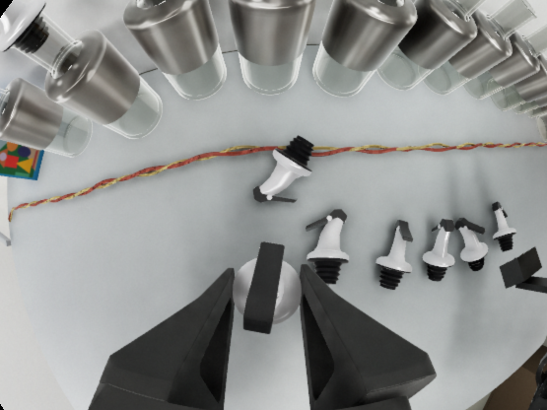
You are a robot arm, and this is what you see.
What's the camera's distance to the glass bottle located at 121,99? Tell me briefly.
The camera is 13.0 cm from the glass bottle located at 121,99.
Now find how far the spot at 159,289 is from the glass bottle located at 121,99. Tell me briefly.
That's roughly 16.6 cm.
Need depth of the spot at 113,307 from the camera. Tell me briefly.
I'd say 19.1 cm.
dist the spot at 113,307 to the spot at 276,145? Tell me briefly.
Close to 23.4 cm.
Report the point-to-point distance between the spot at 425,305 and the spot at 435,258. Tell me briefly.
The distance is about 6.5 cm.
